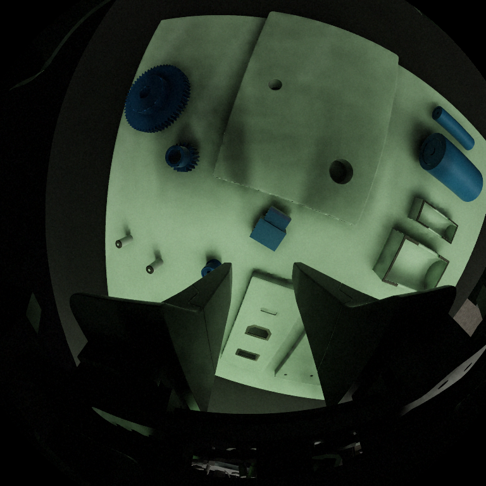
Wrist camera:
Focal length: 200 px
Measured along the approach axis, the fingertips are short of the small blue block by 0.037 m.
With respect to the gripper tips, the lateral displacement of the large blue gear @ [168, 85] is 0.070 m left.
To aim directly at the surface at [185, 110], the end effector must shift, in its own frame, up.
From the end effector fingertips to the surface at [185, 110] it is 0.135 m.
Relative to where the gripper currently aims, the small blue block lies 0.011 m right and 0.018 m up.
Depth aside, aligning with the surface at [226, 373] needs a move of 0.033 m left and 0.177 m down.
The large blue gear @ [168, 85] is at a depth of 0.115 m.
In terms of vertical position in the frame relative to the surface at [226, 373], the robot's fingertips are further up.
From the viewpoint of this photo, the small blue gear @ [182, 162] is 0.126 m away.
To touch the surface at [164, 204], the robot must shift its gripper 0.078 m left, 0.027 m up and 0.063 m forward.
